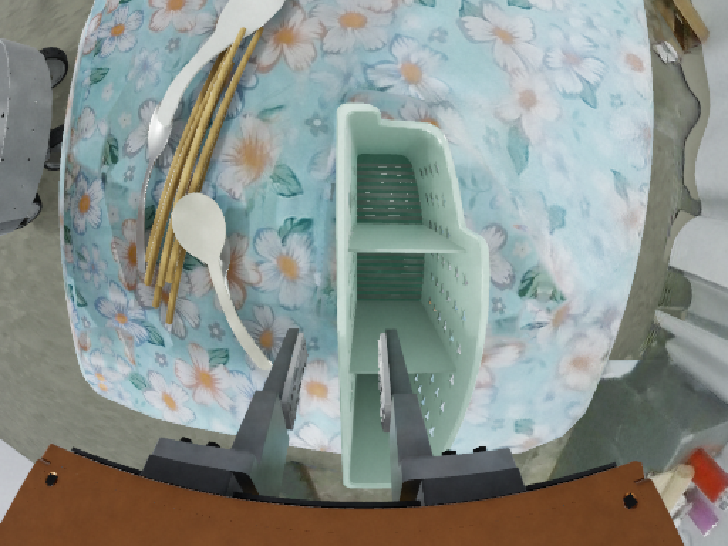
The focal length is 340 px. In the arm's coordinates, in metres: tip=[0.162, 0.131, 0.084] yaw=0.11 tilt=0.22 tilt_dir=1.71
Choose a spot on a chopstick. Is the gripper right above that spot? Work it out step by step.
Chopstick: pixel (168, 250)
Spot straight below the gripper: (343, 337)
Error right in the picture ≈ -0.169 m
Error up in the picture ≈ 0.015 m
Picture right, in the arm's axes = (cos(yaw), sin(yaw)) = (cos(0.11), sin(0.11)) = (0.994, 0.110)
Picture up, in the arm's axes = (-sin(yaw), cos(yaw)) = (-0.110, 0.994)
Move = error right × picture right + error up × picture up = -0.169 × (0.994, 0.110) + 0.015 × (-0.110, 0.994) = (-0.170, -0.004) m
New position = tip + move = (0.162, 0.131) + (-0.170, -0.004) = (-0.008, 0.127) m
Distance to move = √((-0.170)² + (-0.004)²) = 0.170 m
Lined up (within 0.02 m)? 0.170 ≥ 0.02, so no
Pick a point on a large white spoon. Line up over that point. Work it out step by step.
Large white spoon: pixel (242, 12)
Spot straight below the gripper: (343, 337)
Error right in the picture ≈ -0.099 m
Error up in the picture ≈ 0.232 m
Picture right, in the arm's axes = (cos(yaw), sin(yaw)) = (cos(0.11), sin(0.11)) = (0.994, 0.110)
Picture up, in the arm's axes = (-sin(yaw), cos(yaw)) = (-0.110, 0.994)
Move = error right × picture right + error up × picture up = -0.099 × (0.994, 0.110) + 0.232 × (-0.110, 0.994) = (-0.124, 0.220) m
New position = tip + move = (0.162, 0.131) + (-0.124, 0.220) = (0.038, 0.351) m
Distance to move = √((-0.124)² + 0.220²) = 0.253 m
Lined up before moving (within 0.02 m)? 0.253 ≥ 0.02, so no
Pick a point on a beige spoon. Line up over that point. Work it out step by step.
Beige spoon: pixel (209, 228)
Spot straight below the gripper: (343, 337)
Error right in the picture ≈ -0.123 m
Error up in the picture ≈ 0.034 m
Picture right, in the arm's axes = (cos(yaw), sin(yaw)) = (cos(0.11), sin(0.11)) = (0.994, 0.110)
Picture up, in the arm's axes = (-sin(yaw), cos(yaw)) = (-0.110, 0.994)
Move = error right × picture right + error up × picture up = -0.123 × (0.994, 0.110) + 0.034 × (-0.110, 0.994) = (-0.126, 0.020) m
New position = tip + move = (0.162, 0.131) + (-0.126, 0.020) = (0.036, 0.151) m
Distance to move = √((-0.126)² + 0.020²) = 0.128 m
Lined up before moving (within 0.02 m)? 0.128 ≥ 0.02, so no
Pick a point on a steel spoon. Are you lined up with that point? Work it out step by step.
Steel spoon: pixel (159, 137)
Spot straight below the gripper: (343, 337)
Error right in the picture ≈ -0.182 m
Error up in the picture ≈ 0.122 m
Picture right, in the arm's axes = (cos(yaw), sin(yaw)) = (cos(0.11), sin(0.11)) = (0.994, 0.110)
Picture up, in the arm's axes = (-sin(yaw), cos(yaw)) = (-0.110, 0.994)
Move = error right × picture right + error up × picture up = -0.182 × (0.994, 0.110) + 0.122 × (-0.110, 0.994) = (-0.194, 0.101) m
New position = tip + move = (0.162, 0.131) + (-0.194, 0.101) = (-0.032, 0.232) m
Distance to move = √((-0.194)² + 0.101²) = 0.219 m
Lined up (within 0.02 m)? 0.219 ≥ 0.02, so no
